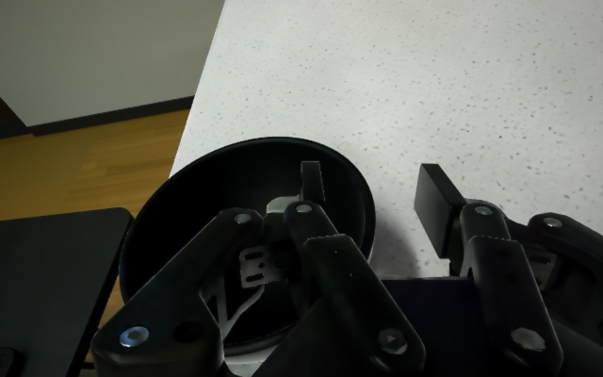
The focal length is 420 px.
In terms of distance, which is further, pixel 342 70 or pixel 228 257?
pixel 342 70

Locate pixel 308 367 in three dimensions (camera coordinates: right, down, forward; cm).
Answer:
(0.1, 3.3, 7.7)

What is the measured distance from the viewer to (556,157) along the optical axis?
256 millimetres

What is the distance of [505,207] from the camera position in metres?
0.24

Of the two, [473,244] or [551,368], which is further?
[473,244]

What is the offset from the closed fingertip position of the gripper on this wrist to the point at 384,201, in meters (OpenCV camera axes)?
(0.026, 0.010, 0.090)

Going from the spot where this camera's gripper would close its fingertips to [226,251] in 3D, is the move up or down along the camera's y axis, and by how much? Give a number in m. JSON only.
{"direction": "down", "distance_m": 0.018}

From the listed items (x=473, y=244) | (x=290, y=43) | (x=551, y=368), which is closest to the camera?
(x=551, y=368)

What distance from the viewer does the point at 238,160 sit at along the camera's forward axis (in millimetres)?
238

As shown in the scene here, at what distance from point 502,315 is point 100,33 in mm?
2000

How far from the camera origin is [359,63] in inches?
14.73

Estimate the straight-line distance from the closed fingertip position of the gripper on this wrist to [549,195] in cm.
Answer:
13.3

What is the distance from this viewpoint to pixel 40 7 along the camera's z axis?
1.67m

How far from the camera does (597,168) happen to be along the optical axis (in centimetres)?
24.4

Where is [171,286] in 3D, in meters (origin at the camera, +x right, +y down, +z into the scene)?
(-0.029, 0.022, 0.092)

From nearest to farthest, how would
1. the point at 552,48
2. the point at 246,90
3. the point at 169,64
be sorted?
the point at 552,48 < the point at 246,90 < the point at 169,64

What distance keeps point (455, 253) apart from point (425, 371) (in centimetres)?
6.5

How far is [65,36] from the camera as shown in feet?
5.76

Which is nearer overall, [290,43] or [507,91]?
[507,91]

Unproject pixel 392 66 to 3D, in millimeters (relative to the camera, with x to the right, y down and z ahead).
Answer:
(79, -105, 360)

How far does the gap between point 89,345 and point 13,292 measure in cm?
10.6

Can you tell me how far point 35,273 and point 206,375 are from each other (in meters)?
0.40

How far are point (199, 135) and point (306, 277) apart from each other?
0.896 ft

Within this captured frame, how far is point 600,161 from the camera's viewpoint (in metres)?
0.25

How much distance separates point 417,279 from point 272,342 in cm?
7.2

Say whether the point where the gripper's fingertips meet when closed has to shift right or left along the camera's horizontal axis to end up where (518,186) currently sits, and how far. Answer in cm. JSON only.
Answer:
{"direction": "right", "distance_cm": 10.2}

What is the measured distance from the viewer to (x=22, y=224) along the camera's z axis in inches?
17.68
